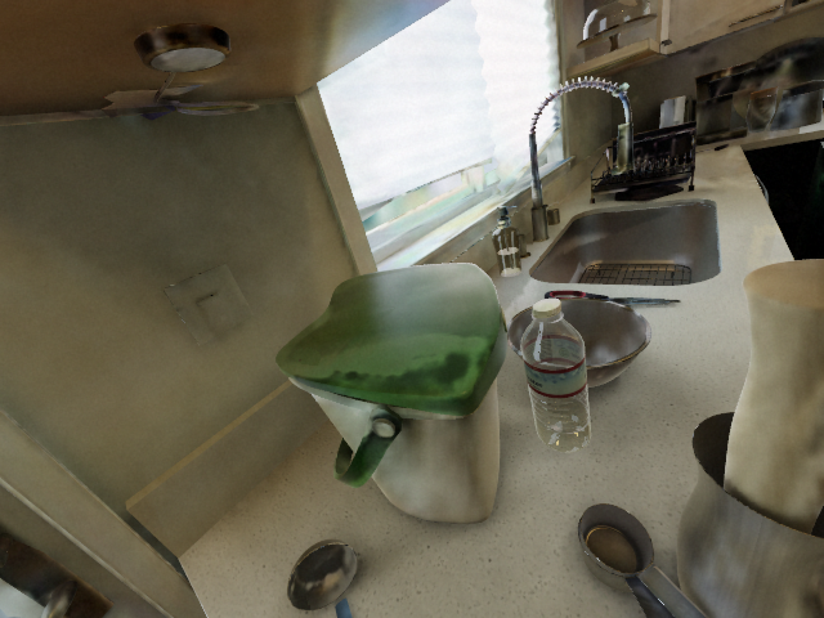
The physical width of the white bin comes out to 18.9 centimeters.
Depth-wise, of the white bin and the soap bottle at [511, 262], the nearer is the white bin.
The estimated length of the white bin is 27.4 centimeters.
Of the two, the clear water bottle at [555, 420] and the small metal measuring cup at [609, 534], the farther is the clear water bottle.
